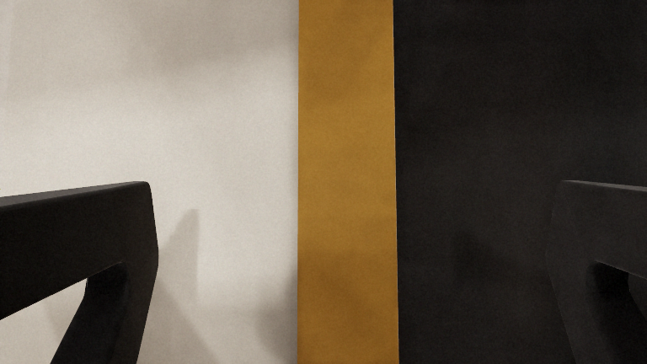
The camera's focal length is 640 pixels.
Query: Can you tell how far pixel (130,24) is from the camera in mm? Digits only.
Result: 148
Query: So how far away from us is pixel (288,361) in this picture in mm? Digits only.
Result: 113
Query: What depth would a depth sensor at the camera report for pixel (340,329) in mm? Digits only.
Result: 106
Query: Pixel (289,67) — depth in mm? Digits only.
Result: 120
